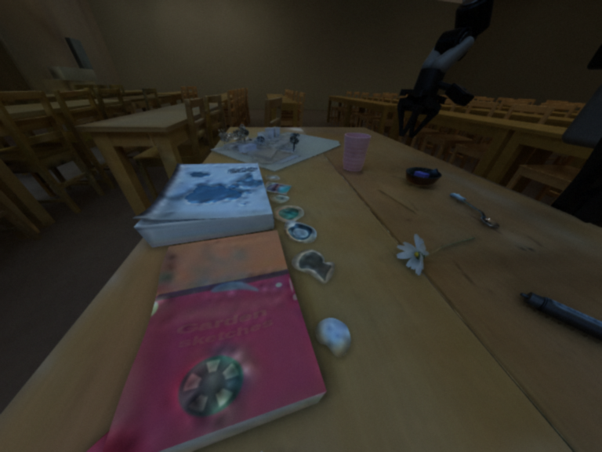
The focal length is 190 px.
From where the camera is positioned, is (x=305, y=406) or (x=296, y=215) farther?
(x=296, y=215)

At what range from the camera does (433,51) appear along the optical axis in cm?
45.9

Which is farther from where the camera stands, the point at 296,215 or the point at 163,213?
the point at 296,215

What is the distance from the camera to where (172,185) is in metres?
0.415

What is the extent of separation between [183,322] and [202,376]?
0.058 meters

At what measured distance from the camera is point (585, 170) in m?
0.190

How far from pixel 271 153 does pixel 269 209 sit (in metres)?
0.414

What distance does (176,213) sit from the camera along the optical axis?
32.1 centimetres

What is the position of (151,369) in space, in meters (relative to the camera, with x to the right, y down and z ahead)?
(-0.125, 0.121, 0.161)

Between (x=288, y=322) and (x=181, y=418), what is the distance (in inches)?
4.04

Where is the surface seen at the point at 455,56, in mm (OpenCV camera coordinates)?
(343, -376, 425)

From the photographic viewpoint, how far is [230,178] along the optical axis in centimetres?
46.3

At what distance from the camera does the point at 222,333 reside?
187 millimetres

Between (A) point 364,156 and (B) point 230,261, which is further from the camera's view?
(A) point 364,156

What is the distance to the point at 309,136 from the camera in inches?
39.37

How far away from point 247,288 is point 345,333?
122 millimetres

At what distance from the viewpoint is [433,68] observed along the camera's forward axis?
1.444ft
